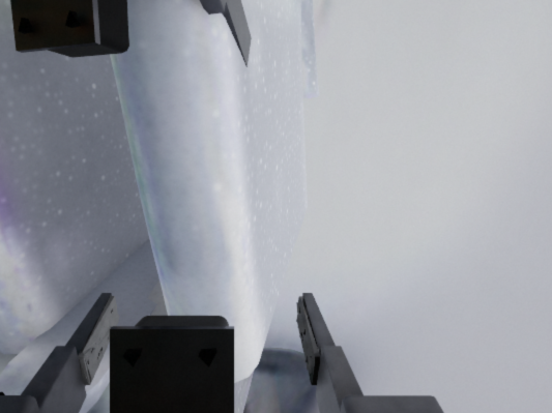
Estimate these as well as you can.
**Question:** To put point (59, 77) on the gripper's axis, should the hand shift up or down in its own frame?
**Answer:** up

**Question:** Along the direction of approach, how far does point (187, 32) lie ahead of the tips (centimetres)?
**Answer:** 1.0

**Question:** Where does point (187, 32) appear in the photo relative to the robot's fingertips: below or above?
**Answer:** above

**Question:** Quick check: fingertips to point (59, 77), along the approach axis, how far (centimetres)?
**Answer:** 11.0

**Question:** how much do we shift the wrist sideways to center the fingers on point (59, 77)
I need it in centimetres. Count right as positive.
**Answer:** -10.0

